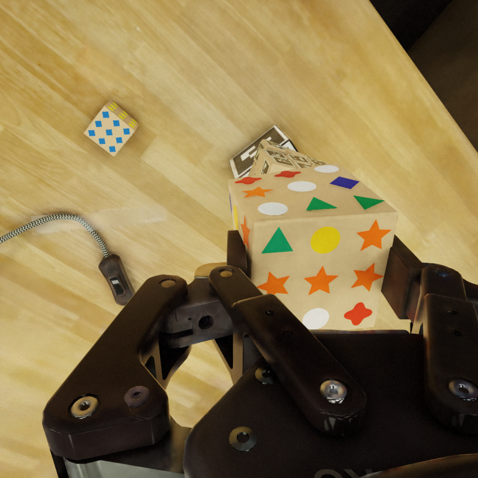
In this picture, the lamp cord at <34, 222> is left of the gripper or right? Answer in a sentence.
Relative to the end effector, the lamp cord at <34, 222> falls on the left.
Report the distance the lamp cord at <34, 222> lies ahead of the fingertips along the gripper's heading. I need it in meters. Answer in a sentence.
The fingertips would come level with the lamp cord at <34, 222> after a forward move of 0.172 m.
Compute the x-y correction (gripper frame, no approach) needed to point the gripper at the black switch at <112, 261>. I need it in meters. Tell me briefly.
You'd move 0.161 m left and 0.103 m down.
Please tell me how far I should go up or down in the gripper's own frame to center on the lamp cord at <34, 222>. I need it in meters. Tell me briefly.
It's 0.057 m down.
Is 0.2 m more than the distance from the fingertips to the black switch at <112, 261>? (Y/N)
N
